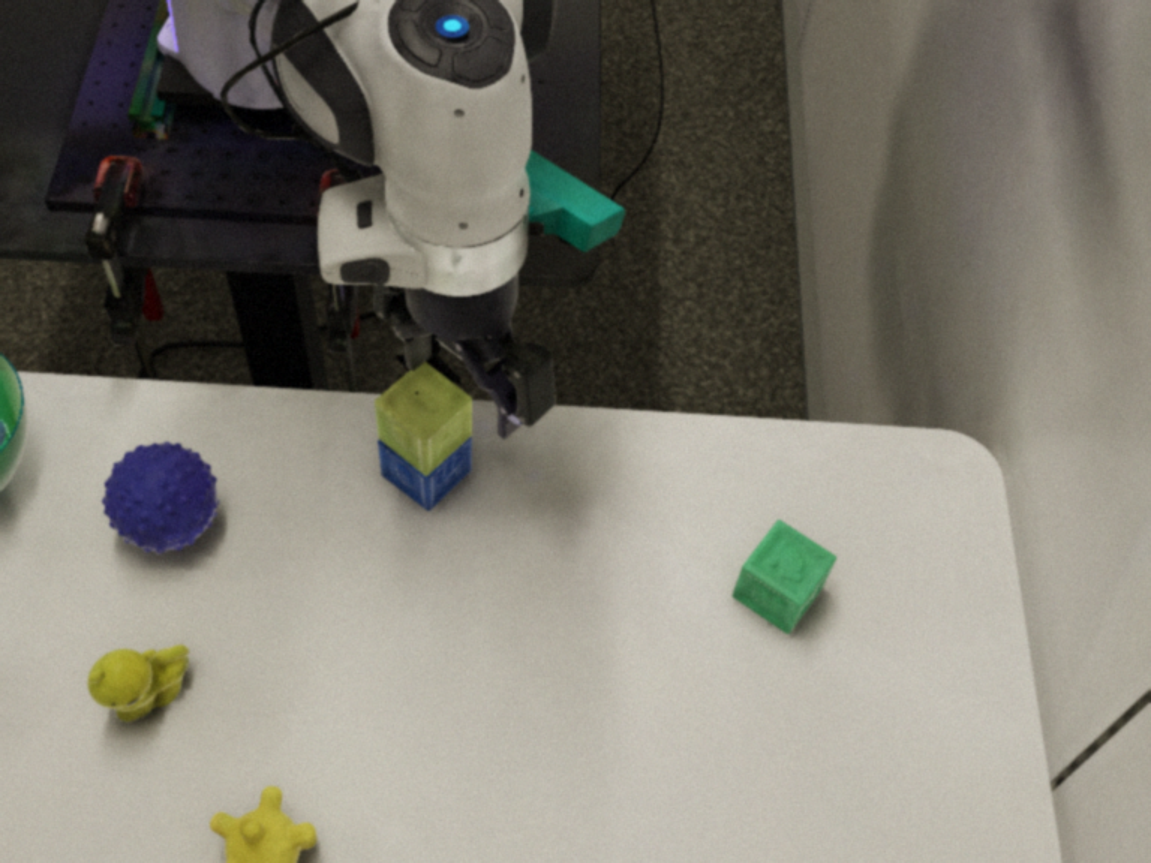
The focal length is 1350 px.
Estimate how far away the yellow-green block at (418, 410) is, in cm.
111.3
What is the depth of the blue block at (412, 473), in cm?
111.5
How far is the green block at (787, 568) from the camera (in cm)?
108.6
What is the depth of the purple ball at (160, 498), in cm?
98.0
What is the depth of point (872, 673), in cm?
104.4
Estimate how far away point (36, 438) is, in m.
1.113
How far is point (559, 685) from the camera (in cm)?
102.3
